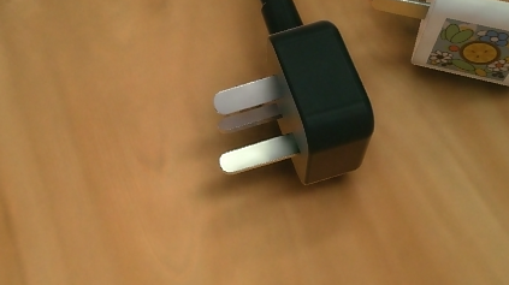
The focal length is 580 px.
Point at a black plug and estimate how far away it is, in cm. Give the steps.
Location: (317, 60)
Edge pixels: (252, 81), (370, 142)
Size in the image = sqrt((370 - 252)^2 + (142 - 81)^2) = 133 px
Actual size ≈ 3.4 cm
Distance from the camera = focal length * actual size / size in the image = 580 * 3.4 / 133 = 14.8 cm
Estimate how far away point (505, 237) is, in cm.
15.7
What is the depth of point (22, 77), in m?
0.19
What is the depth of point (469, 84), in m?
0.18
